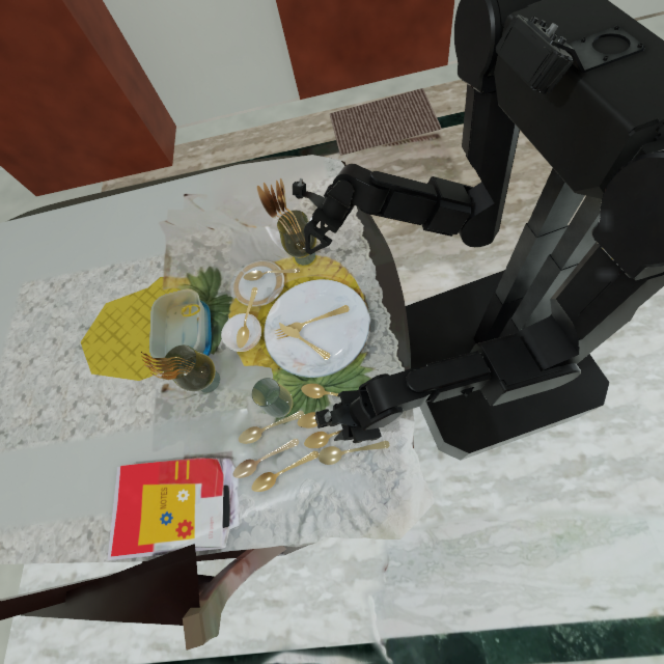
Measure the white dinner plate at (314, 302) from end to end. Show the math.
Actual span ~ 26.4 cm
Edge pixels: (264, 328), (370, 328)
Apparent span = 370 - 264 = 106 px
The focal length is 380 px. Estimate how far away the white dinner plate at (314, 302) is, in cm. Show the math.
Distance = focal length * actual span / apparent span = 380 * 26.4 / 106 = 94.6 cm
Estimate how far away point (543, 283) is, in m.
0.876
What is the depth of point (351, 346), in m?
0.905
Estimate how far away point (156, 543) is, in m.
0.774
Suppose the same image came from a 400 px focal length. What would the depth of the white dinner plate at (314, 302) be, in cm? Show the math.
Distance = focal length * actual span / apparent span = 400 * 26.4 / 106 = 99.6 cm
